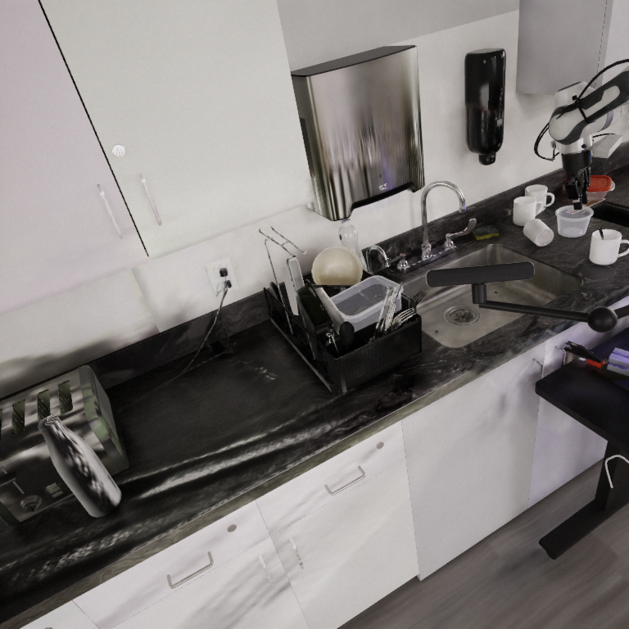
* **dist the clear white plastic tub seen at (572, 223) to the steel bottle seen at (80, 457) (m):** 1.6
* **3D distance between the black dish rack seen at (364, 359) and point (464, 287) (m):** 0.8
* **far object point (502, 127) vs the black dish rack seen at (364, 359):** point (502, 127)
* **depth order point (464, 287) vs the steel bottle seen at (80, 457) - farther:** point (464, 287)
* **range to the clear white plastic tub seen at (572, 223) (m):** 1.6
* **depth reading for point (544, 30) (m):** 1.5
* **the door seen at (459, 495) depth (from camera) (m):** 1.5
